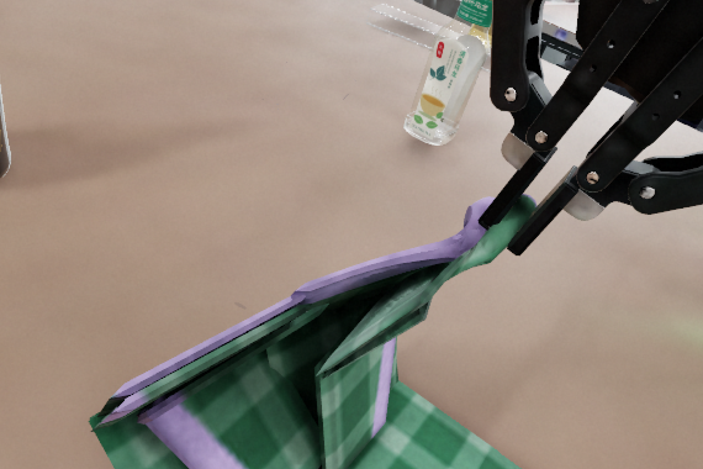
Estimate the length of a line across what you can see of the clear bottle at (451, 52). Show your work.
Actual span ≈ 6.8 cm
Endpoints: (431, 44), (483, 65)
Span in the image = √((483 - 431)² + (65 - 44)²) = 56 px
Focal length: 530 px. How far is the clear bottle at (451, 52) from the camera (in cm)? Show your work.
Depth = focal length × actual span / span in the image = 530 × 6.8 / 56 = 64.4 cm
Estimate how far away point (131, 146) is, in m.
0.487
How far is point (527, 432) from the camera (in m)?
0.349
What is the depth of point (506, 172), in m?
0.680
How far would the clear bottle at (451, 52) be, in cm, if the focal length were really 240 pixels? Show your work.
Depth = focal length × actual span / span in the image = 240 × 6.8 / 56 = 29.1 cm
